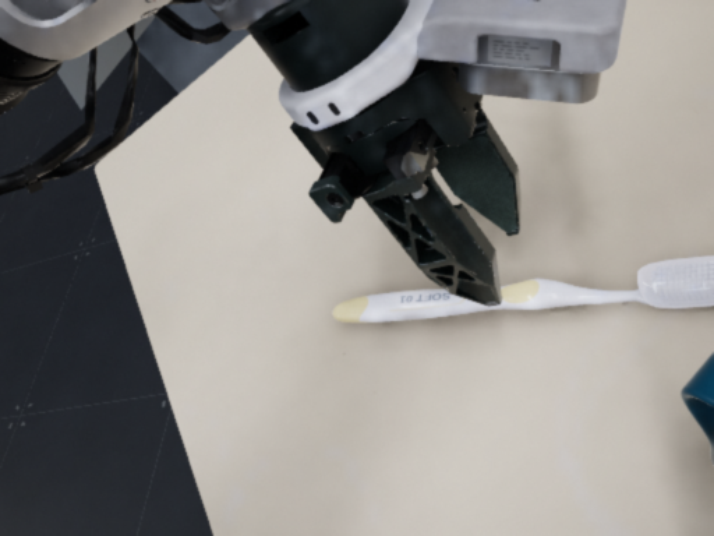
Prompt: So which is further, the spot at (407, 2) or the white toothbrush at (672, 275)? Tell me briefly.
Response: The white toothbrush at (672, 275), I'd say.

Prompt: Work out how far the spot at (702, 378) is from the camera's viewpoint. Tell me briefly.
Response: Estimated at 19.7cm.

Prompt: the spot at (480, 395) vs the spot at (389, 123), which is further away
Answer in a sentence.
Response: The spot at (480, 395) is further.

